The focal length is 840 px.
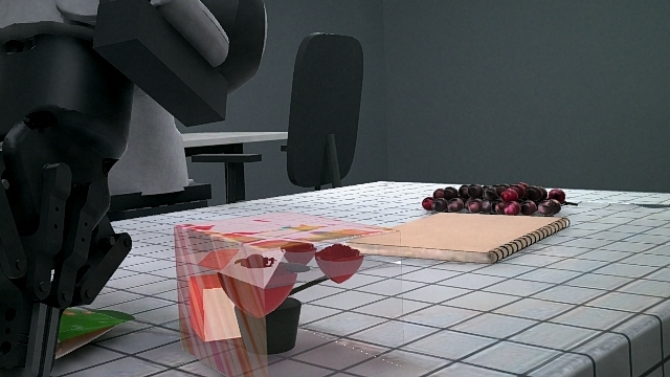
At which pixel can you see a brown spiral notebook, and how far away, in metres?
(428, 231), 0.797 metres

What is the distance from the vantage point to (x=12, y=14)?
1.431 feet

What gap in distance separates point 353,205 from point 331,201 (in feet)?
0.21

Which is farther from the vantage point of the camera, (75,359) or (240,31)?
(240,31)

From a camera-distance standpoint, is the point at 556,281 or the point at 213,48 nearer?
the point at 213,48

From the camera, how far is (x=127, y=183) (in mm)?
1179

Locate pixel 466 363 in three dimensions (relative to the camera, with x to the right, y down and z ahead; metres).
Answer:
(0.067, 0.090, 0.429)

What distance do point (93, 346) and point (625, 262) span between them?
41.6cm

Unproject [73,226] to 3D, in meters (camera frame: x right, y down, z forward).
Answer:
(-0.135, 0.020, 0.434)

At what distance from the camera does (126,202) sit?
116.2 centimetres

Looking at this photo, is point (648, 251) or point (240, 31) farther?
point (648, 251)

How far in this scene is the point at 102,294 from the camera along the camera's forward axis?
623 millimetres

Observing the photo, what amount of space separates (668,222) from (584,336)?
1.461ft

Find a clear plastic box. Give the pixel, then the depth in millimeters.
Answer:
(302, 309), 386 millimeters

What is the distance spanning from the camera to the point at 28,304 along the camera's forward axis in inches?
15.96

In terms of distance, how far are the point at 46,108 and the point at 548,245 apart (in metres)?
0.49

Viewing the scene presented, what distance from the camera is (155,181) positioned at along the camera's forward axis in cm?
119.0

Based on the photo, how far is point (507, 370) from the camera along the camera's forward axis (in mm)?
417

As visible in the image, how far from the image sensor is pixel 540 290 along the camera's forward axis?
0.58 m
